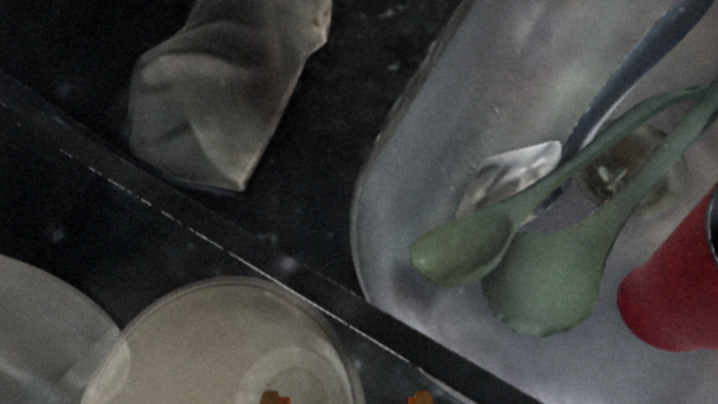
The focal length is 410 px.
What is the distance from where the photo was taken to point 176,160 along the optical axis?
201 mm

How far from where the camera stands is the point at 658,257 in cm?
22.7

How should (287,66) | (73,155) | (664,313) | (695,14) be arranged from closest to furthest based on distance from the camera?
(73,155), (287,66), (664,313), (695,14)

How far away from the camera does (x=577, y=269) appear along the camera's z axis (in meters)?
0.257

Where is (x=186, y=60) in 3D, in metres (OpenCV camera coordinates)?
(-0.073, -0.059, 0.175)

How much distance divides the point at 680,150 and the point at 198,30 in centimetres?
31.6

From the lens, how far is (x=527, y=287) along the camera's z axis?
0.861ft

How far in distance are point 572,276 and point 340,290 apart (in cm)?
21.1

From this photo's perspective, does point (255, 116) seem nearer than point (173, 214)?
No

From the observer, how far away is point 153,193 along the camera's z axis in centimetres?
11.7

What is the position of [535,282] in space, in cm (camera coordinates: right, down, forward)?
(11.2, 5.1, 26.1)

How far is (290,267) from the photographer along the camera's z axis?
10.4 cm

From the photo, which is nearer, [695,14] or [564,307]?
[564,307]

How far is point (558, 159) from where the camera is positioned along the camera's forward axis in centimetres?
30.9

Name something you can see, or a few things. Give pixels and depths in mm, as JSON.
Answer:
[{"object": "grey cloth", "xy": [251, 59], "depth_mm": 187}, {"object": "green ladle", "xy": [566, 287], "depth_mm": 258}, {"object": "green serving spoon", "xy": [495, 225], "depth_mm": 278}]

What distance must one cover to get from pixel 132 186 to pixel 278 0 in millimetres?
120

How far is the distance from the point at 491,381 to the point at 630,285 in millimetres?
242

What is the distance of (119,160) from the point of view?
0.402ft
